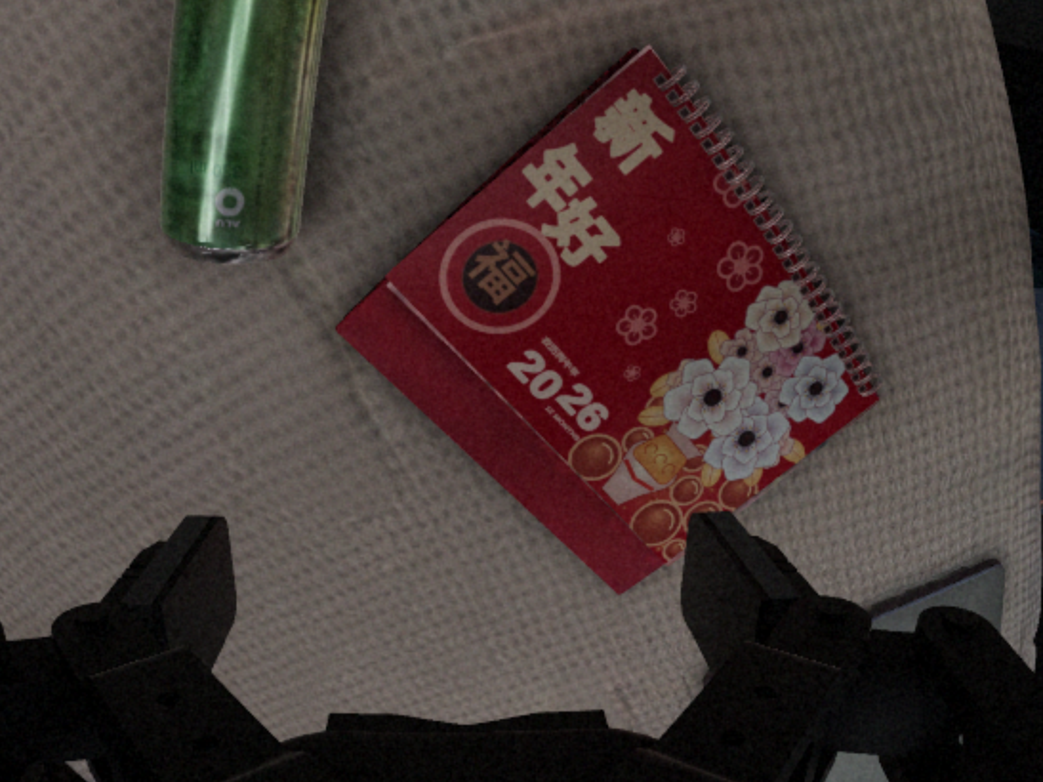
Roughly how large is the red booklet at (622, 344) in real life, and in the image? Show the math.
True size ≈ 17.9 cm
Endpoints: (484, 470), (777, 204)
Size in pixels = √((777 − 484)² + (470 − 204)²) = 396 px
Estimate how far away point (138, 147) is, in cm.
30.8
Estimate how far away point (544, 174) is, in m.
0.297
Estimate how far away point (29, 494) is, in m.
0.402
